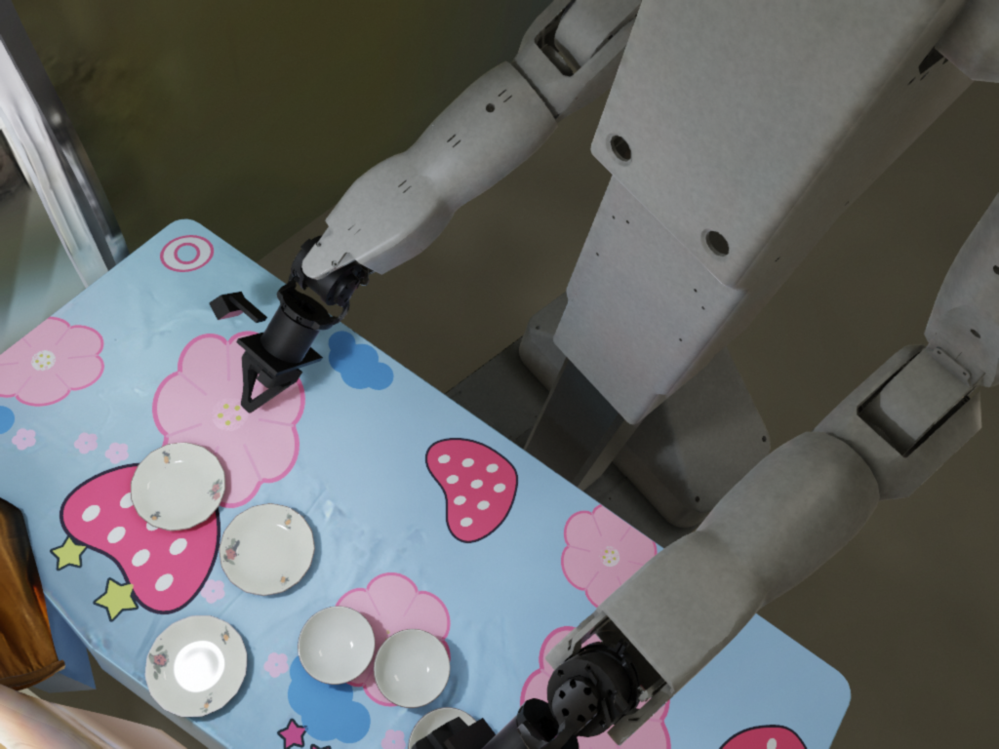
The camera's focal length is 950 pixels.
(1) How far should the jaws open to grab the large white flowered plate at (188, 497)? [millimeters]
Solution: 115 millimetres
(2) Planning a pinch grasp on the white flowered saucer dish at (250, 541): how wide is it? [millimeters]
Solution: 114 millimetres
(3) How far is it from the white bowl at (399, 675) over to the white flowered saucer dish at (250, 541)? [millimeters]
Solution: 249 millimetres
(4) Can you tell whether the white bowl at (399, 675) is broader than 70 millimetres? True or false?
Solution: true
